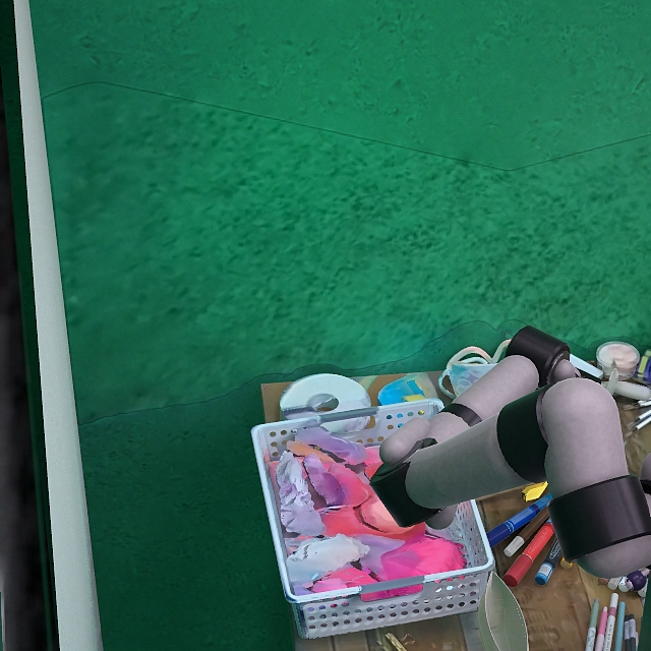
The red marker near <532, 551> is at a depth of 2.61 m.
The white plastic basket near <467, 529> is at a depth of 2.58 m.
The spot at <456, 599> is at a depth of 2.49 m.
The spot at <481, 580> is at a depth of 2.47 m.
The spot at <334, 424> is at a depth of 2.78 m.
